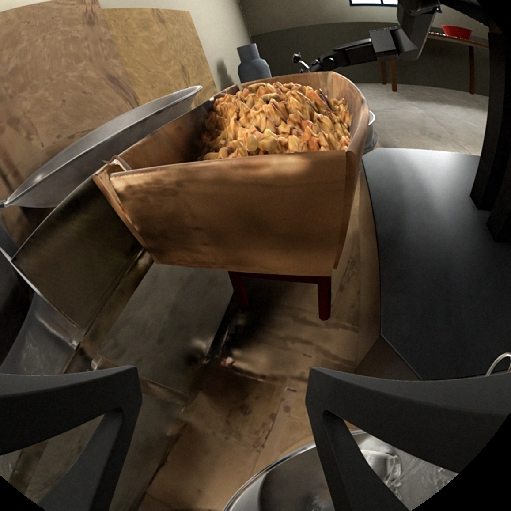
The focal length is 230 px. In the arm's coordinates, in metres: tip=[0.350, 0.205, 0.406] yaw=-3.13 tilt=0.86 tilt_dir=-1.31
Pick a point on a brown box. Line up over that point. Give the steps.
Brown box: pixel (237, 206)
Spot straight below the gripper: (292, 420)
Offset right in the image ≈ -0.002 m
Offset up in the image ≈ 0.159 m
Image right, in the arm's axes = (cos(yaw), sin(yaw)) = (cos(-3.13), sin(-3.13)) = (-1.000, -0.012)
Image up, in the arm's axes = (-sin(yaw), cos(yaw)) = (0.012, -1.000)
Move = offset right × image right + offset up × image up = -0.002 × (-1.000, -0.012) + 0.159 × (0.012, -1.000) = (0.004, -0.159) m
Target = tip + move = (0.350, 0.205) + (0.004, -0.159) = (0.354, 0.046) m
Length of the move = √(0.004² + (-0.159)²) = 0.159 m
Lined up to begin with (within 0.02 m)? 0.159 ≥ 0.02, so no
